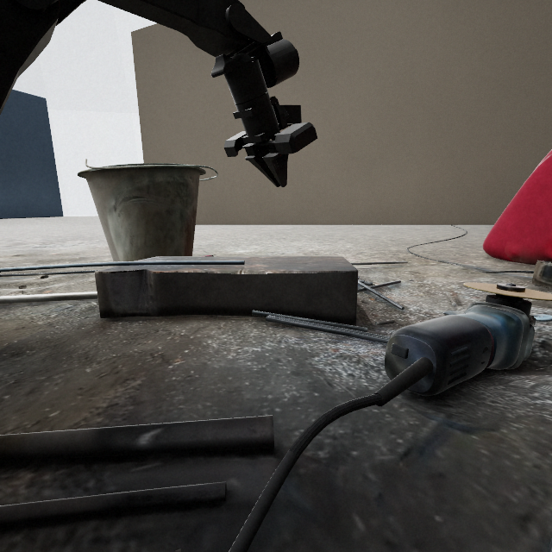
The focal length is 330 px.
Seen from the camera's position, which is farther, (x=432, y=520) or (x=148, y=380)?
(x=148, y=380)

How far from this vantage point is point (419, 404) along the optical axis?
24.7 centimetres

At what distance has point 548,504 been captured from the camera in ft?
0.512

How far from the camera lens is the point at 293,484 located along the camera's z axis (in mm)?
173

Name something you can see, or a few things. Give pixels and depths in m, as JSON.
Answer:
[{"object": "long grey metal rod", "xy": [237, 262], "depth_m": 0.458}, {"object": "steel rod", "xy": [366, 337], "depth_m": 0.402}, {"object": "dark power cord", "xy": [306, 436], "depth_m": 0.163}, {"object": "grey bucket", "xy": [128, 199], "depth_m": 0.760}]

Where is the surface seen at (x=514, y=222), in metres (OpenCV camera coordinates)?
(0.582, -0.132, 0.818)

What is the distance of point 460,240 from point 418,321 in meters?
0.988

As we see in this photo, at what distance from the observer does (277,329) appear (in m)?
0.406

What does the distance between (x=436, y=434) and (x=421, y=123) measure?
241.4 cm

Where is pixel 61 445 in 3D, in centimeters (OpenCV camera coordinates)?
(-12.1, 9.6, 18.9)

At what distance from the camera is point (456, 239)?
134.9 cm

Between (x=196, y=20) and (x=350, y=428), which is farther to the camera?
(x=196, y=20)

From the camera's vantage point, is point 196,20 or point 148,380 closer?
point 148,380

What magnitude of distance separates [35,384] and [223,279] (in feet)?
0.719

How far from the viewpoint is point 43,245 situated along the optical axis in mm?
1527

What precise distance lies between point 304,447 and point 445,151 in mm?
2439

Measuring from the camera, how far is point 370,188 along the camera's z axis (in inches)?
94.21

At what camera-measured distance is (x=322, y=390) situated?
0.884 feet
